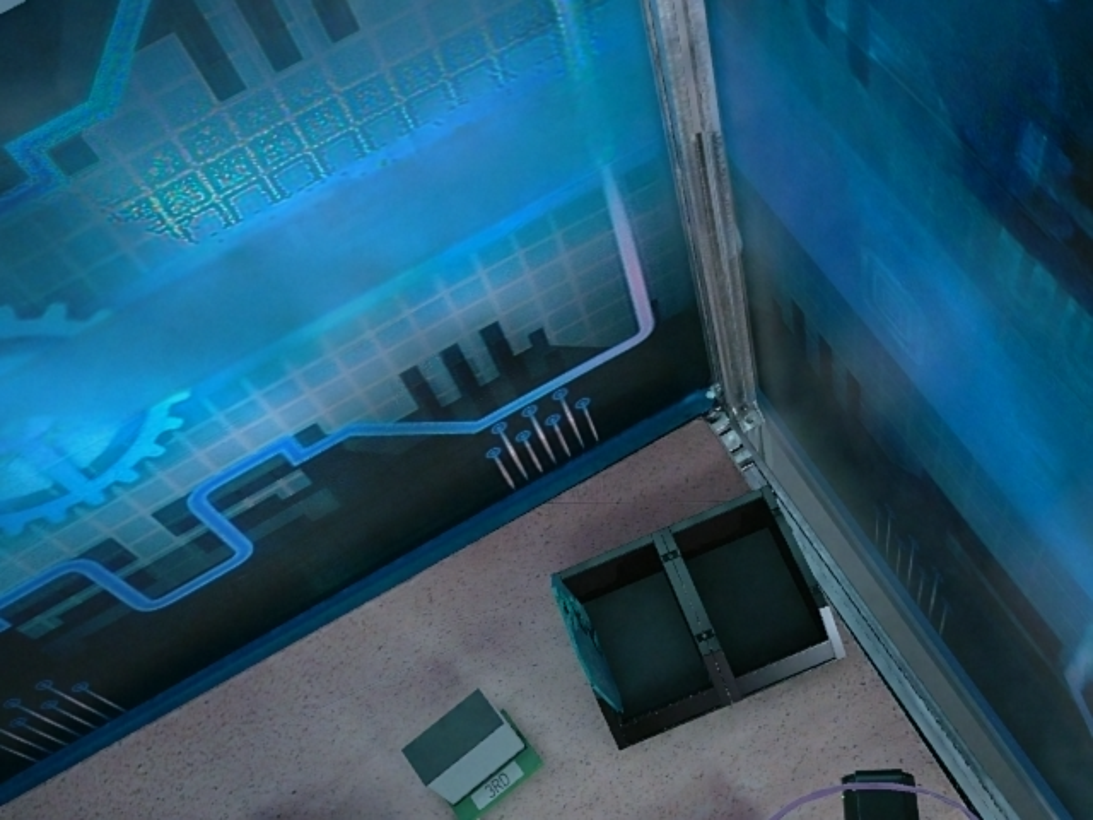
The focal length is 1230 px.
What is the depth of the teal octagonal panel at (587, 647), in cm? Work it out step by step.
Actual span ≈ 13.0 cm
Endpoints: (561, 580), (611, 707)
Span in the image = √((611 - 561)² + (707 - 580)²) = 136 px
Depth = focal length · actual span / span in the image = 1230 · 13.0 / 136 = 117.6 cm
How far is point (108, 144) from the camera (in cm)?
81.0
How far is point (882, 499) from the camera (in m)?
1.165
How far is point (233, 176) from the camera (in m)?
0.879
